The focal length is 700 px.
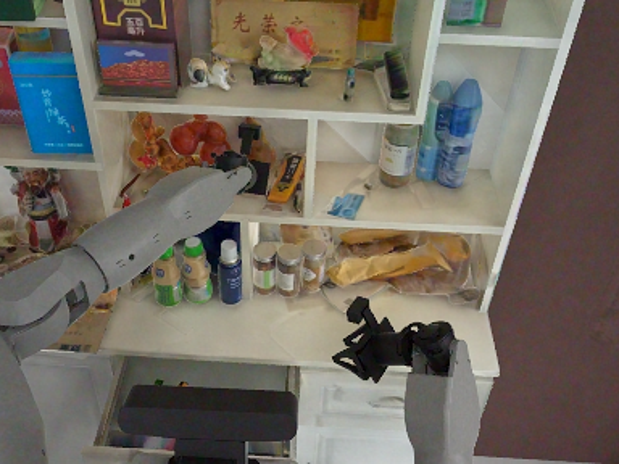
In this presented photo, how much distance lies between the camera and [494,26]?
1185mm

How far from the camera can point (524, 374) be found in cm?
209.1

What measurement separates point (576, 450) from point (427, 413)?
147.5 centimetres

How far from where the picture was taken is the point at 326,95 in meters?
1.31

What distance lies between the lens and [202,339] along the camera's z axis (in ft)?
4.98

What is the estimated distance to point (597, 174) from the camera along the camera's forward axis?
160.3 cm

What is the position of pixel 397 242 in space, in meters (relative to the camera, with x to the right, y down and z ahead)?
(0.200, 0.024, 1.615)

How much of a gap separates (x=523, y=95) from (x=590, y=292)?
72.1cm

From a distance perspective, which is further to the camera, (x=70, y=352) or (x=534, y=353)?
(x=534, y=353)

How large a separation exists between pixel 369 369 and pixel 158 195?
1.524 ft

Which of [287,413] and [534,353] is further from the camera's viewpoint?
[534,353]

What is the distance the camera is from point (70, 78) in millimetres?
1269

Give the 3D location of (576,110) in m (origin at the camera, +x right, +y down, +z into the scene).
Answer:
(0.559, -0.255, 1.494)

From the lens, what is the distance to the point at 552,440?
231.4 centimetres

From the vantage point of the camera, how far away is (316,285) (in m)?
1.62

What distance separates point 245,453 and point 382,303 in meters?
0.95

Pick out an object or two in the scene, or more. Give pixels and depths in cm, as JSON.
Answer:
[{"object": "silver lidded jar", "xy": [261, 269], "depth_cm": 156.4}, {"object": "colourful statue", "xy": [44, 236], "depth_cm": 164.4}, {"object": "picture plaque", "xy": [157, 74], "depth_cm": 127.1}]

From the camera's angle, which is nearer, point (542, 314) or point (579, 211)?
point (579, 211)
